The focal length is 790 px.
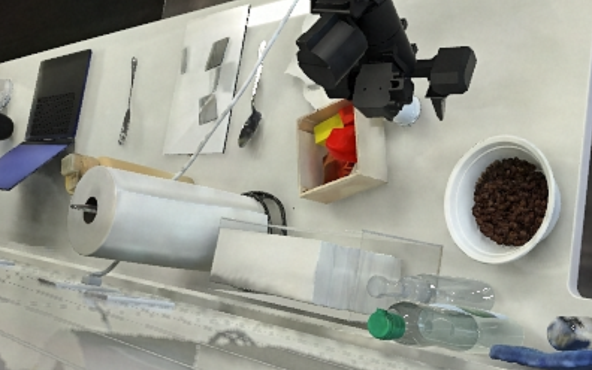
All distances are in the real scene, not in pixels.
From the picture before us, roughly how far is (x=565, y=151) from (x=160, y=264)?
617 mm

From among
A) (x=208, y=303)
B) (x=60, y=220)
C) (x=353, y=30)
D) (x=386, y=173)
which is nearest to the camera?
(x=353, y=30)

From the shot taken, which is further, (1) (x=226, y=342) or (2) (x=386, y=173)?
(2) (x=386, y=173)

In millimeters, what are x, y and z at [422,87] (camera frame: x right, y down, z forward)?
(185, -144, 1157)

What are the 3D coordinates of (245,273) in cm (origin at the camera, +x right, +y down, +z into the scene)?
(-7.1, 12.4, 111.8)

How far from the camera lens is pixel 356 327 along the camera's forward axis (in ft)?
3.823

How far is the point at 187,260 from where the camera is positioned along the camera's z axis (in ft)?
4.024

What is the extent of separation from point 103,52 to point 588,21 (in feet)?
4.385

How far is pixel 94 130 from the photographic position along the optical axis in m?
1.942

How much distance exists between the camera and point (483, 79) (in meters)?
1.076

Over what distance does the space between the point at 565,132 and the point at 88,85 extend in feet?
4.515

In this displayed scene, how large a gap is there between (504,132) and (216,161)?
25.36 inches

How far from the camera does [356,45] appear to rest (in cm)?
86.8

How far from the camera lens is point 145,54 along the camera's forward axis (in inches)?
71.71

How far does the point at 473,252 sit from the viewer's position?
0.970 meters

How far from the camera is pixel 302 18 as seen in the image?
1.401m

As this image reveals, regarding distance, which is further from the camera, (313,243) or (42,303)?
(313,243)
